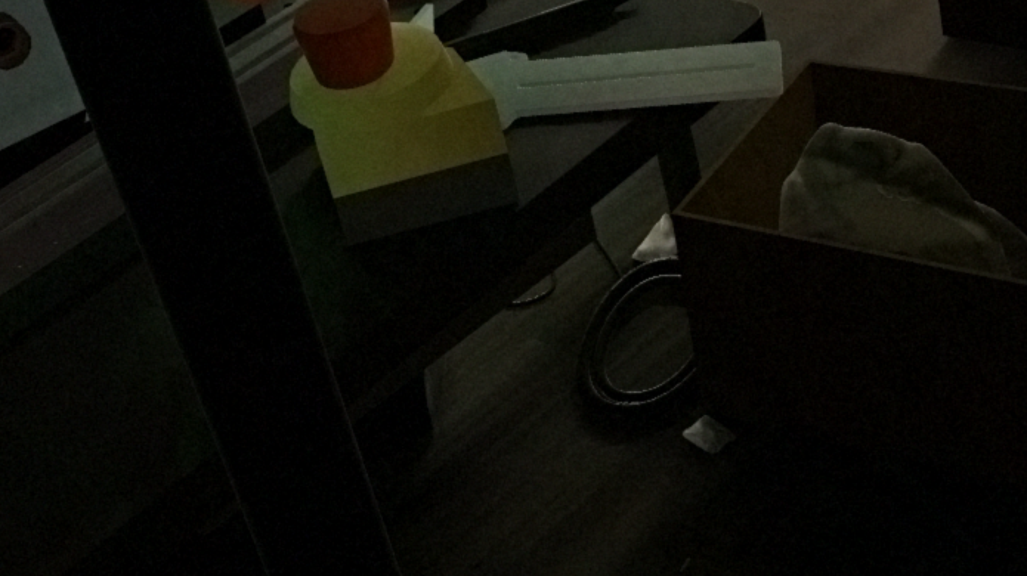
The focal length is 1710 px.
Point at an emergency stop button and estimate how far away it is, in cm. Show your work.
Location: (387, 123)
Opposite edges: (307, 127), (481, 81)
Span in pixels = sqrt((481 - 307)^2 + (127 - 81)^2) = 180 px
True span ≈ 7.5 cm
Distance from the camera = focal length * true span / span in pixels = 1710 * 7.5 / 180 = 71.2 cm
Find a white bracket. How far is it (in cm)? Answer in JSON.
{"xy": [701, 73], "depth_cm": 75.8}
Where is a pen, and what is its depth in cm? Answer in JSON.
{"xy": [597, 6], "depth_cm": 82.8}
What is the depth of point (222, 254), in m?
0.388
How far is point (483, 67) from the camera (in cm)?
81.4
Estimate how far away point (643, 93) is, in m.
0.757
